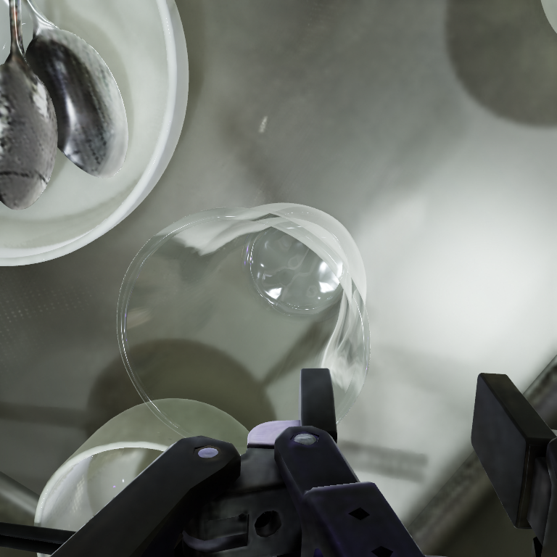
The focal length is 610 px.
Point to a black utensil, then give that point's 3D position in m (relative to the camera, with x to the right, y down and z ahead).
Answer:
[27,544], at (-0.114, 0.120, 0.276)

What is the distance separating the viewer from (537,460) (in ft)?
0.410

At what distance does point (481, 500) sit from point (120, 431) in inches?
7.19

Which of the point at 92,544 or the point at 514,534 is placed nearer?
the point at 92,544

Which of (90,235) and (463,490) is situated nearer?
(90,235)

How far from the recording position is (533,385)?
30.0 cm

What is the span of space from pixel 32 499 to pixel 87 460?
0.290 feet

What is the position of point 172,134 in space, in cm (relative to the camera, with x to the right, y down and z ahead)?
(-4.3, -5.8, 24.7)

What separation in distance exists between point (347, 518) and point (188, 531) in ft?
0.128

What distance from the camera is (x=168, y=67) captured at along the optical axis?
9.17 inches

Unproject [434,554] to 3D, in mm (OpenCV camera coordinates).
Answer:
(82, 146, 322)

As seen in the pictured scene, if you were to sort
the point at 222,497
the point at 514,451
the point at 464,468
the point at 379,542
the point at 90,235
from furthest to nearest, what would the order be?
the point at 464,468, the point at 90,235, the point at 514,451, the point at 222,497, the point at 379,542

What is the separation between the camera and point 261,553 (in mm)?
116

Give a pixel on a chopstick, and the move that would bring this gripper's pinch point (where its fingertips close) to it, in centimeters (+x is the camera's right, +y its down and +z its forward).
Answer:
(41, 531), offset (-13.9, 8.0, 10.9)

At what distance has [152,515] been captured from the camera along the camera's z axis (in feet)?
0.309

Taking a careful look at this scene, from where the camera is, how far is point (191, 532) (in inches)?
4.43

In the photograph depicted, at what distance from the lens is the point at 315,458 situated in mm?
111

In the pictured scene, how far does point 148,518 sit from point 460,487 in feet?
0.869

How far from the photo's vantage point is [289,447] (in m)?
0.114
